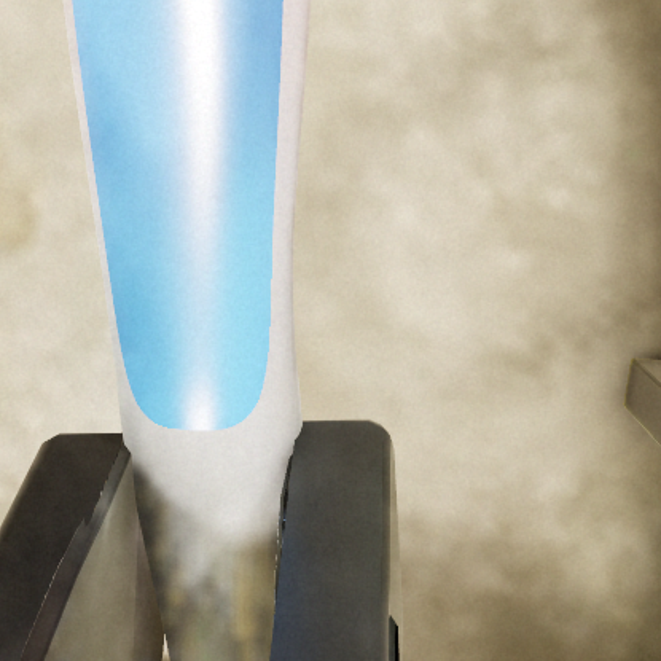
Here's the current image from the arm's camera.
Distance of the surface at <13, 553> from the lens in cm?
9.3 centimeters
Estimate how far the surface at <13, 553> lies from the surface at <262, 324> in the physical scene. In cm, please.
2.1 centimeters
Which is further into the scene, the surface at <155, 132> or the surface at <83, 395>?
the surface at <83, 395>
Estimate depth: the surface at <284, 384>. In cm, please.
10.1 centimeters
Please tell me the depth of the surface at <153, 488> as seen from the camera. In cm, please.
10.3 centimeters
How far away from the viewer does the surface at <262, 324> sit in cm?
9.9 centimeters
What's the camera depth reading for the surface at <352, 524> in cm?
9.4 centimeters
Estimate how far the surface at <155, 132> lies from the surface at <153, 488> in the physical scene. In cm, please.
2.4 centimeters
